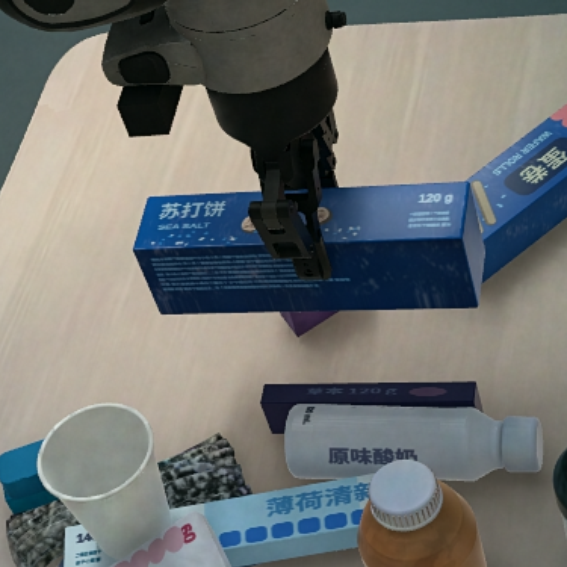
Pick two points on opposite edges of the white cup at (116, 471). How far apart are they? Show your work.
Physical size: about 7.2 cm
Endpoints: (71, 513), (154, 438)
Apparent size = sqrt((154 - 71)^2 + (513 - 438)^2) = 112 px
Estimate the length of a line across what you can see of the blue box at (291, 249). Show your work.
Physical size: about 22.3 cm
Endpoints: (134, 254), (483, 244)
Apparent size = sqrt((483 - 134)^2 + (254 - 244)^2) = 349 px
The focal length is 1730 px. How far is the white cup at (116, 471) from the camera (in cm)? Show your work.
Depth = focal length * physical size / apparent size = 1730 * 7.2 / 112 = 111.2 cm
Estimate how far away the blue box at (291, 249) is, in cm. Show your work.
Depth = focal length * physical size / apparent size = 1730 * 22.3 / 349 = 110.5 cm
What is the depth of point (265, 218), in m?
1.012
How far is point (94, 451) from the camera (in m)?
1.133
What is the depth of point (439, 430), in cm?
110.5
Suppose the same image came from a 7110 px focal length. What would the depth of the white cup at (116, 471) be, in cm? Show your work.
Depth = focal length * physical size / apparent size = 7110 * 7.2 / 112 = 457.1 cm
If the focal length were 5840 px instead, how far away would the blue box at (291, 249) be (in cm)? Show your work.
Depth = focal length * physical size / apparent size = 5840 * 22.3 / 349 = 373.2 cm
